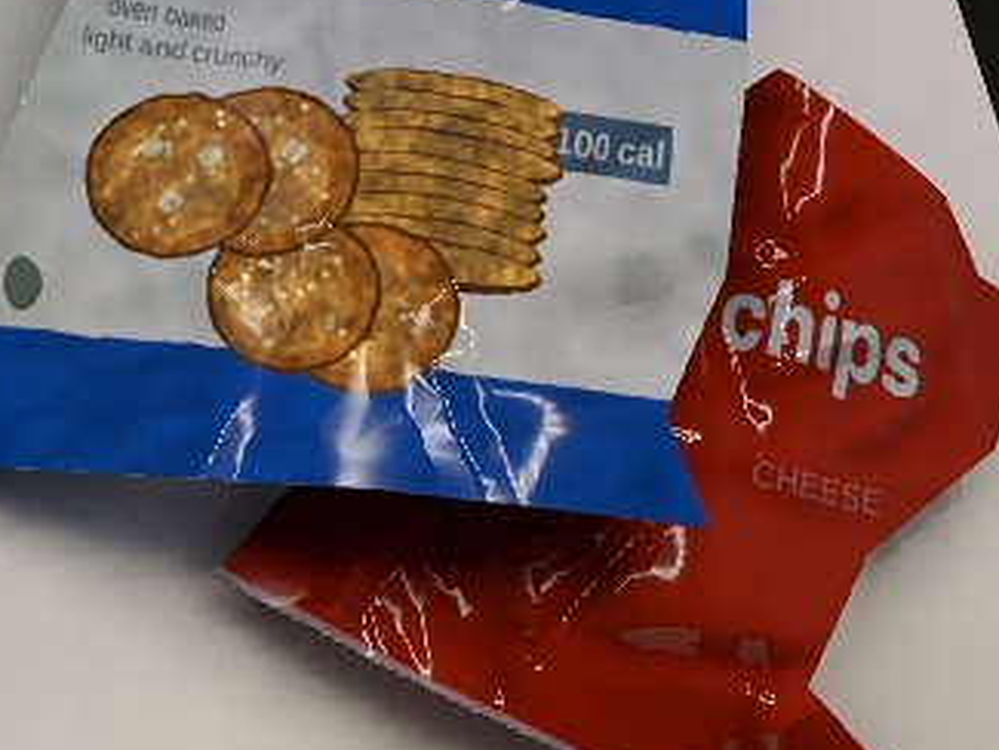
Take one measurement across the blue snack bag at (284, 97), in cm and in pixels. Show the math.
Physical size ≈ 13.2 cm
Edge pixels: (34, 75), (740, 139)
Size in pixels = sqrt((740 - 34)^2 + (139 - 75)^2) = 709 px
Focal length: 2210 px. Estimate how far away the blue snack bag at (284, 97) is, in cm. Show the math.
Distance from the camera = focal length * physical size / size in pixels = 2210 * 13.2 / 709 = 41.1 cm
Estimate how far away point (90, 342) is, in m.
0.38
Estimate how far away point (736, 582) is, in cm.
38.9
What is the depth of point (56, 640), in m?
0.38
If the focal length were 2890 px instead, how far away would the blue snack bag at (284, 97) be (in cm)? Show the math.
Distance from the camera = focal length * physical size / size in pixels = 2890 * 13.2 / 709 = 53.8 cm
